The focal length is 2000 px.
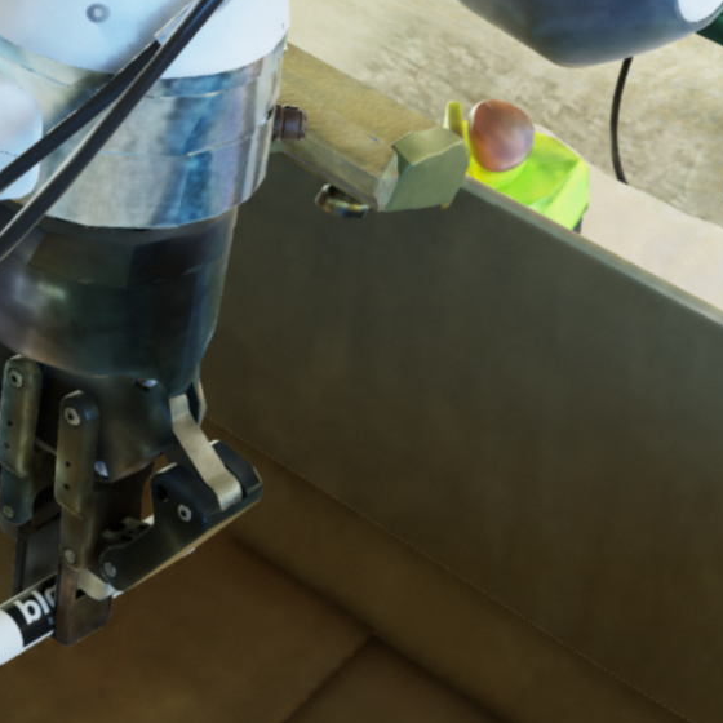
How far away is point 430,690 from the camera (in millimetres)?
828

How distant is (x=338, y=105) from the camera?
601mm

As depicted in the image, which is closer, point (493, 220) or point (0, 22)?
point (0, 22)

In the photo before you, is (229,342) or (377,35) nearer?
(229,342)

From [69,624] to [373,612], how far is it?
0.215m

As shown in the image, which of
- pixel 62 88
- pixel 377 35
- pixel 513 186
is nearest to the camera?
pixel 62 88

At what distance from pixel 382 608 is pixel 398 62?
1.610m

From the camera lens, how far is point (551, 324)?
26.14 inches

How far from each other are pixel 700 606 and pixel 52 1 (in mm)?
322

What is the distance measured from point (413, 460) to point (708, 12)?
26.4cm

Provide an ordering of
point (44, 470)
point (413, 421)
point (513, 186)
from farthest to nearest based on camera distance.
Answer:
point (513, 186) > point (413, 421) > point (44, 470)

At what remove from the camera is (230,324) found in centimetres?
77.9

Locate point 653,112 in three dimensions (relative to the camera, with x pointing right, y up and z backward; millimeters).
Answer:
(339, 288, -2319)

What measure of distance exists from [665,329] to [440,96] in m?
1.723

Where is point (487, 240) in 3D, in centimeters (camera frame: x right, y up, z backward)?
(4.2, 4.0, -66.4)

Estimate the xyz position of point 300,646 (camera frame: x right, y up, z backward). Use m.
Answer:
(-0.026, -0.119, -0.836)

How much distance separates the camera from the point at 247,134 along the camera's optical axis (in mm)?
532

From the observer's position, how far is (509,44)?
7.903ft

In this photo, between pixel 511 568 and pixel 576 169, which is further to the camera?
pixel 576 169

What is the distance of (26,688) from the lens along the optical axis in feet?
2.671

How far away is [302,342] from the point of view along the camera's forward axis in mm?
756

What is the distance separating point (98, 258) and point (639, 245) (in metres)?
0.541

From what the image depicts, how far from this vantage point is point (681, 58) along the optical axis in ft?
7.870
